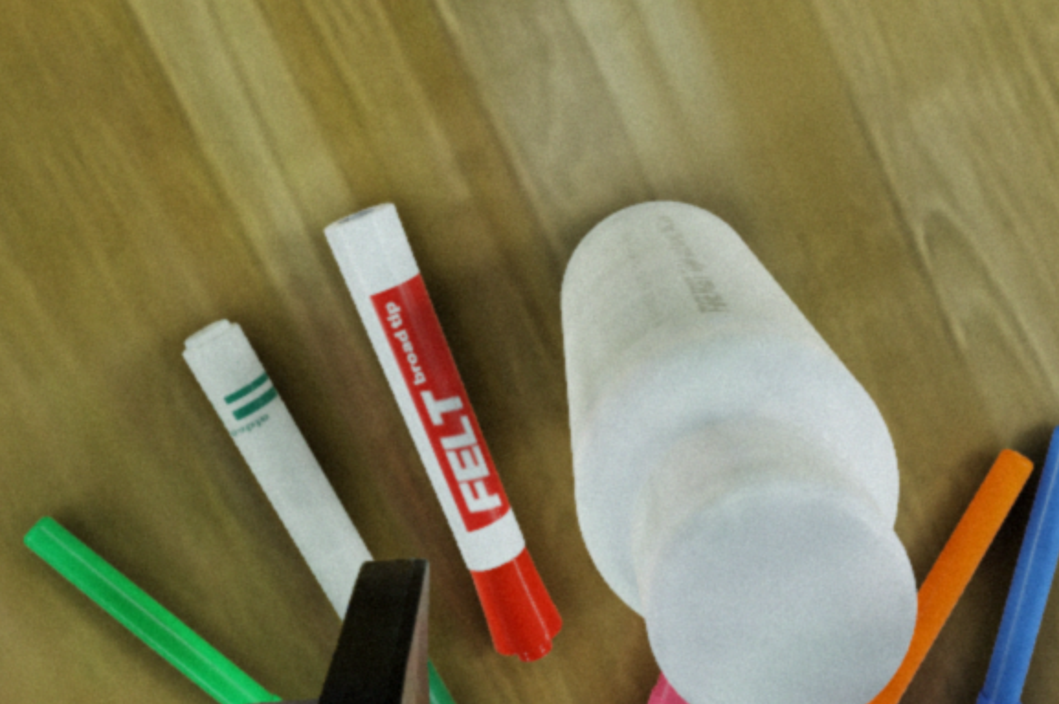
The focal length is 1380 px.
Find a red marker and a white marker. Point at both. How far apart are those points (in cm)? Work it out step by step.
Red marker: pixel (406, 351), depth ≈ 32.7 cm
White marker: pixel (230, 373), depth ≈ 33.0 cm
Offset across the image ≈ 4.3 cm
Depth offset = 33.0 − 32.7 = 0.3 cm
Total distance = √(offset across the image² + depth offset²) = √(4.3² + 0.3²) = 4.3 cm
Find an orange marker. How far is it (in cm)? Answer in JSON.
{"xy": [1015, 473], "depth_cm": 34.5}
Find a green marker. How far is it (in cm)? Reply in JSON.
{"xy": [189, 655], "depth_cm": 34.9}
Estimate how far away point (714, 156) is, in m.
0.34
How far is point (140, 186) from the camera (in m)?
0.34
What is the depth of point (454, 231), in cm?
34.0
